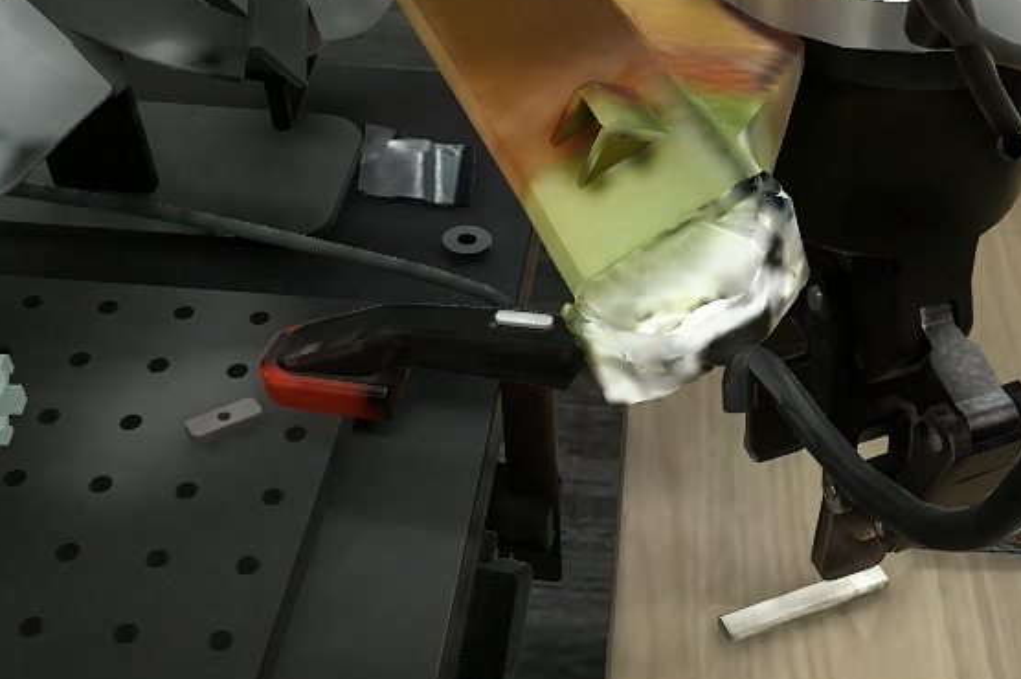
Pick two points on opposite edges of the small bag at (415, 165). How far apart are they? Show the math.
Real span ≈ 4.5 cm
Opposite edges: (362, 158), (473, 174)
Apparent span = √((473 - 362)² + (174 - 158)²) = 112 px
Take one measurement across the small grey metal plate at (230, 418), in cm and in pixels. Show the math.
Real span ≈ 2.2 cm
Opposite edges: (188, 434), (261, 407)
Apparent span = √((261 - 188)² + (434 - 407)²) = 78 px
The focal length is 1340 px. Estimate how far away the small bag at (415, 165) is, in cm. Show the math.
Depth = focal length × real span / apparent span = 1340 × 4.5 / 112 = 53.8 cm
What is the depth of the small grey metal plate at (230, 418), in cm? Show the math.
Depth = focal length × real span / apparent span = 1340 × 2.2 / 78 = 37.8 cm
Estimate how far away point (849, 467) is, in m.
0.186
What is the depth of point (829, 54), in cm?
26.8
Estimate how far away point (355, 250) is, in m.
0.433
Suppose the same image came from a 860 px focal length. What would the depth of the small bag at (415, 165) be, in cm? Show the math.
Depth = focal length × real span / apparent span = 860 × 4.5 / 112 = 34.6 cm
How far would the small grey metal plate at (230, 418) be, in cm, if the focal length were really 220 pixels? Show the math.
Depth = focal length × real span / apparent span = 220 × 2.2 / 78 = 6.2 cm
